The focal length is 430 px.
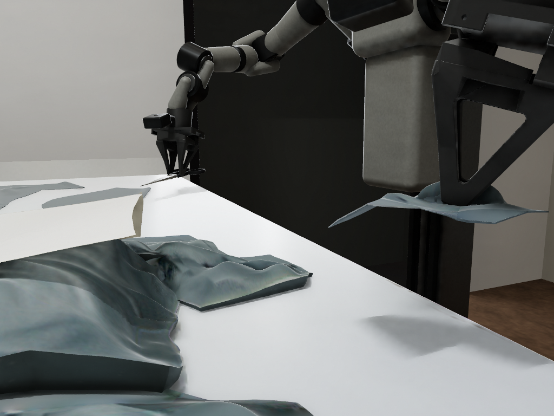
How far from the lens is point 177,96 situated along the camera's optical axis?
3.075ft

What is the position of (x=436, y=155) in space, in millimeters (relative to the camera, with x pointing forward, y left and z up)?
(866, -318, 104)

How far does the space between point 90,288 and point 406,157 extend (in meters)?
0.709

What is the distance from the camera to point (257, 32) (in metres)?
1.166

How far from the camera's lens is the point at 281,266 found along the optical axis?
376 millimetres

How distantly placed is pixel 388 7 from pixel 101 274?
0.252m

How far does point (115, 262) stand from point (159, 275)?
43mm

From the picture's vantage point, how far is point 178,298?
0.346 meters

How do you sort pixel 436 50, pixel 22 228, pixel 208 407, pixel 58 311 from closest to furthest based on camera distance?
pixel 208 407 → pixel 58 311 → pixel 22 228 → pixel 436 50

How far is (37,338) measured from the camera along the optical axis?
0.671 feet

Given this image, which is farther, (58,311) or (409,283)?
(409,283)

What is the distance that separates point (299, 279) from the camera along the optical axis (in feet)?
1.224

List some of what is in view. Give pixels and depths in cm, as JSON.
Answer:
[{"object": "black handled scissors", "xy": [199, 170], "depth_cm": 99.7}, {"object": "small grey fabric scrap", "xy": [488, 202], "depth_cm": 24.7}]

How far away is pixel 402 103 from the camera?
84.9 centimetres

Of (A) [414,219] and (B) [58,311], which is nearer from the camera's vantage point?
(B) [58,311]

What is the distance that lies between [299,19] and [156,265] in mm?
836

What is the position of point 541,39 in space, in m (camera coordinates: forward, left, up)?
(0.219, -0.134, 0.085)

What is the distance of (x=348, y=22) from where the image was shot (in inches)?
10.35
